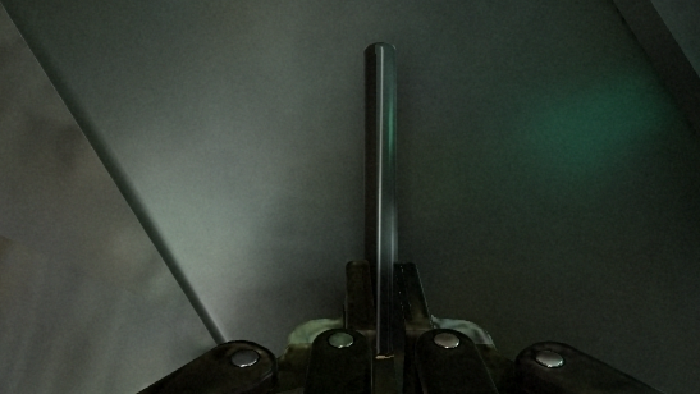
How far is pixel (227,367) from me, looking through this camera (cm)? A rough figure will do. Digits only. 10
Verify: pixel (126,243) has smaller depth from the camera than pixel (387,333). Nope
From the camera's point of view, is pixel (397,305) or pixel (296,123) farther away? pixel (296,123)
